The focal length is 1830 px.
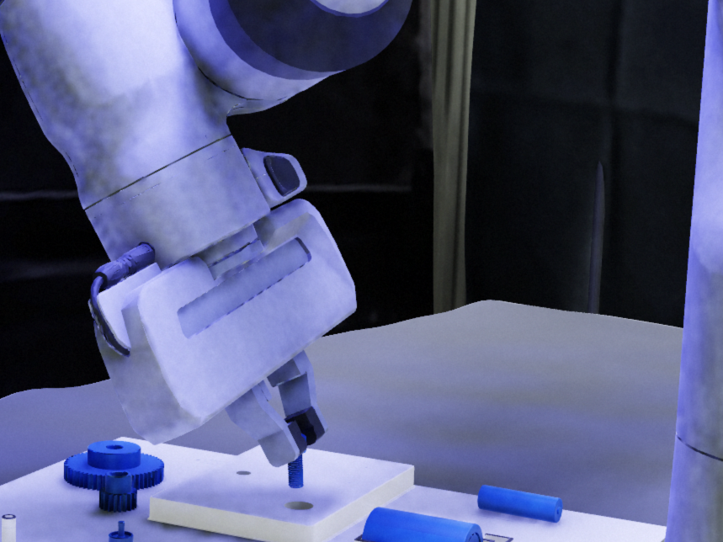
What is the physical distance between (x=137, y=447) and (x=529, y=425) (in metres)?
0.336

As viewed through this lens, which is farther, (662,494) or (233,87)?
(662,494)

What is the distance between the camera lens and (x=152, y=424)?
0.893m

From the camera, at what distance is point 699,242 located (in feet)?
2.319

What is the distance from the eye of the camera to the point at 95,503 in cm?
108.9

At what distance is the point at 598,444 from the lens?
1.303 m

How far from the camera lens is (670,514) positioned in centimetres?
73.2

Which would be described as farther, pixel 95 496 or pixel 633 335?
pixel 633 335

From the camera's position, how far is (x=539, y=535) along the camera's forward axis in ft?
3.495

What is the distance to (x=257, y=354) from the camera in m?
0.948

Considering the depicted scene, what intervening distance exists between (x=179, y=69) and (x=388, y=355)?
2.191ft

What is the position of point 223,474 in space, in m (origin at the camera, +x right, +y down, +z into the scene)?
(-0.084, 0.124, 1.114)

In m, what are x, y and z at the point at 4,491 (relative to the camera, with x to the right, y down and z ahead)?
(-0.216, 0.134, 1.104)

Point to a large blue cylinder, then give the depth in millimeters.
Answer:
(415, 528), 971 millimeters

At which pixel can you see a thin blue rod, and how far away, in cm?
(524, 503), 109.3 cm

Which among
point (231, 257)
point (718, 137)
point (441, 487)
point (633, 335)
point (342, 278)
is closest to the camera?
point (718, 137)

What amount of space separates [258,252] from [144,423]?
0.397 ft

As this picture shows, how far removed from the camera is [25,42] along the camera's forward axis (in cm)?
93.0

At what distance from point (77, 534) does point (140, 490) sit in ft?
0.317
